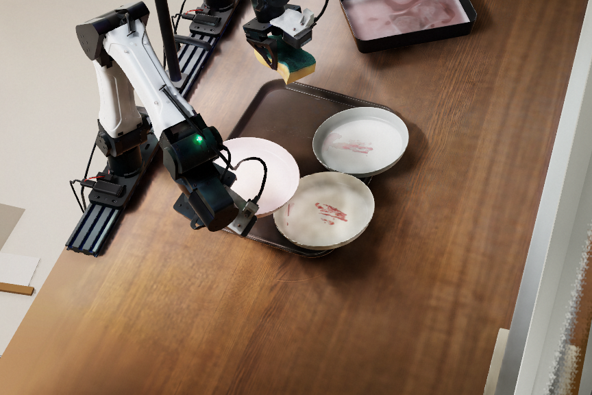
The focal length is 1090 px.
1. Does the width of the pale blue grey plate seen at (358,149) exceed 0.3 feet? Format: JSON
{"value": true}
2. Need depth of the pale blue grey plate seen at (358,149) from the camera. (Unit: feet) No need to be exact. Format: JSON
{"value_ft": 7}
